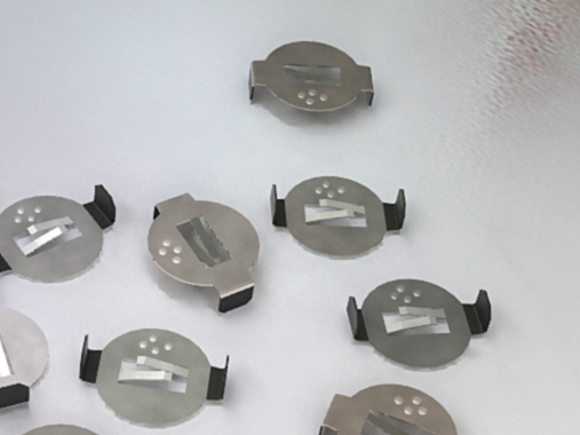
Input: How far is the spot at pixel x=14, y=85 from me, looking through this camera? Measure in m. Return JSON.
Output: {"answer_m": 0.272}
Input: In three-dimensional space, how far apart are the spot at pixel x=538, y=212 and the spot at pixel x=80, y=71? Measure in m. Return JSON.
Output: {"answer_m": 0.081}
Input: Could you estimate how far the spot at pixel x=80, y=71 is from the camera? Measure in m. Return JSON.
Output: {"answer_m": 0.276}
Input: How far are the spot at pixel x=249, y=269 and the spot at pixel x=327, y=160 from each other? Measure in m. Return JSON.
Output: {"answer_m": 0.032}
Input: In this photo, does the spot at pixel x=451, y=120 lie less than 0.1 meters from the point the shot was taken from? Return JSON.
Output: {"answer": false}
